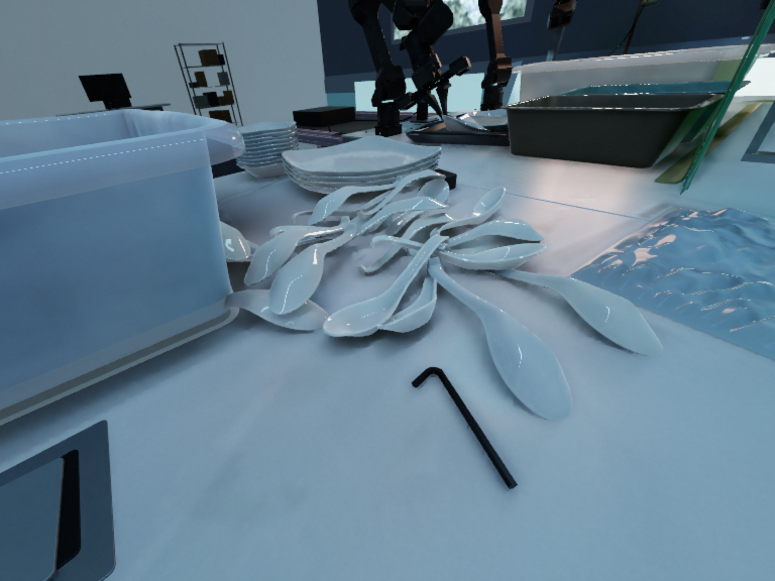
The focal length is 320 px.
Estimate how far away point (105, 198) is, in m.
0.181
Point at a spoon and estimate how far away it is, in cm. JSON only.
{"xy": [424, 302], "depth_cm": 27.6}
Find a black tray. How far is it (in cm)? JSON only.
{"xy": [433, 132], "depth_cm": 80.3}
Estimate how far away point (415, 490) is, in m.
0.155
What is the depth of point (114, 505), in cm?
16.0
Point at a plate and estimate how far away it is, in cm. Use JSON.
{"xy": [364, 150], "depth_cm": 67.0}
